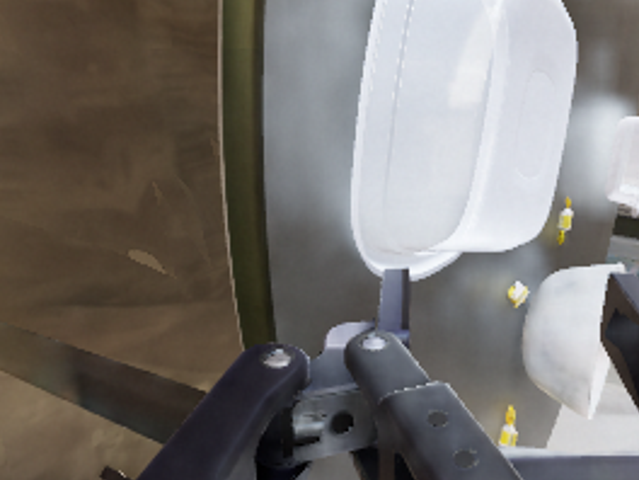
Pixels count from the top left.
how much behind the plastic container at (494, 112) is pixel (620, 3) About 0.475 m.
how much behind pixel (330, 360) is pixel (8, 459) About 0.897 m.
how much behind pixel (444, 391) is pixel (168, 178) About 1.055 m.
